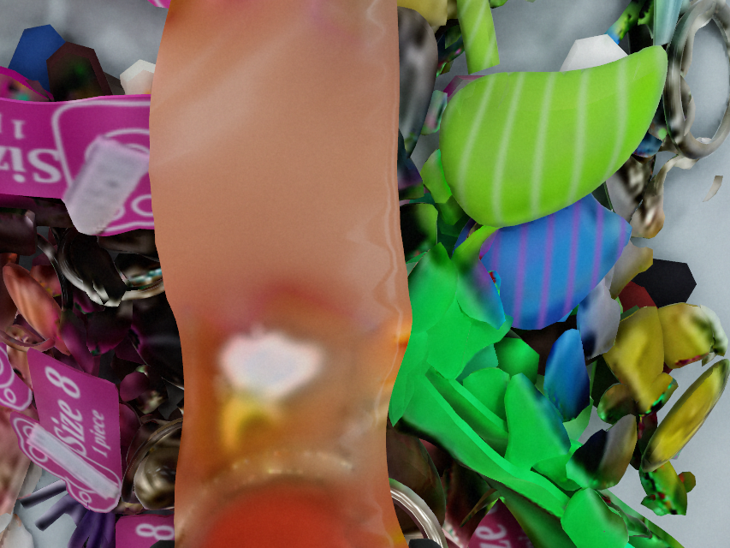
> what depth is the spot at <463, 455> at
5.9 inches
> Do you think the spot at <111, 530> or the spot at <650, 360> is closer to the camera?
the spot at <650, 360>
> The spot at <286, 533>: less than 2 inches from camera? Yes or no?
no
> Distance from the spot at <76, 379> to the spot at <41, 262>?
1.2 inches
> i need the depth for the spot at <76, 379>
6.5 inches
> Out of the spot at <41, 262> and the spot at <437, 164>, which is closer in?
the spot at <437, 164>
> Please determine how far apart the spot at <437, 164> and the spot at <463, 455> are.
1.9 inches
